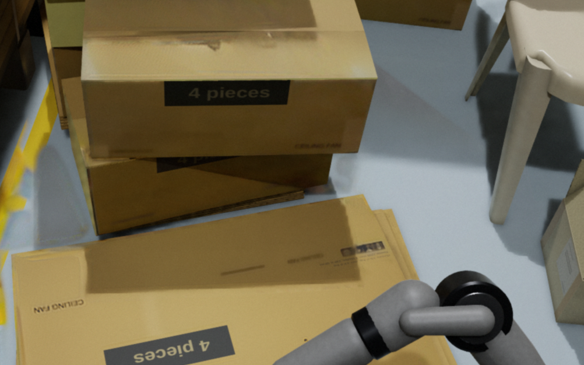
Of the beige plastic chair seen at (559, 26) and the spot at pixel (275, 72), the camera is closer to the spot at pixel (275, 72).
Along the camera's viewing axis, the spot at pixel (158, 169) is 5.5ft out.
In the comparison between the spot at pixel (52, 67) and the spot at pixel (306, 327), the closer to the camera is the spot at pixel (306, 327).
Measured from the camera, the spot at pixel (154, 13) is 5.2ft away.
